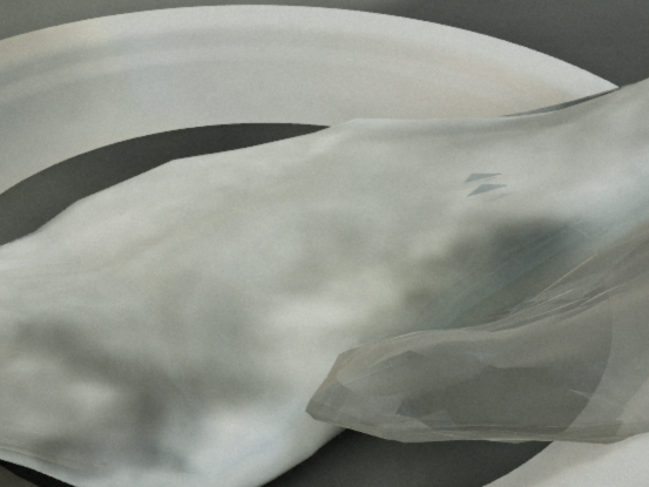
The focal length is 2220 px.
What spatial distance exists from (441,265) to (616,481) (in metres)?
0.04

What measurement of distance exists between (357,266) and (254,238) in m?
0.01

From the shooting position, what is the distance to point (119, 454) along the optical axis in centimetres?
28.0

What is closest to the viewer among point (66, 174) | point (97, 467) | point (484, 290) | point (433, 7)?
point (97, 467)

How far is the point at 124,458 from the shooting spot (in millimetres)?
280

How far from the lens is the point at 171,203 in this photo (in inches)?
12.65

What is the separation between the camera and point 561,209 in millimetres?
313

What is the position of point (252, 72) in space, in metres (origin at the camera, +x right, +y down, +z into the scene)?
(-0.012, -0.029, 0.375)

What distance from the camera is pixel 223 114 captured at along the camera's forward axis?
0.37 meters

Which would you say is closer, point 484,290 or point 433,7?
point 484,290

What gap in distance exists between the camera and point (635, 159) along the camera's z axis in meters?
0.32

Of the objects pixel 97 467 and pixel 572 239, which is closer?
pixel 97 467

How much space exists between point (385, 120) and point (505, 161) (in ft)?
0.08

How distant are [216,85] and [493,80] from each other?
0.153 ft

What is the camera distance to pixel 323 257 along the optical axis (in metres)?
0.31

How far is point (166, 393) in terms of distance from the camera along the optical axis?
287mm

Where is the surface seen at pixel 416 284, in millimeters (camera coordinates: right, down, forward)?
(12, 6, 303)
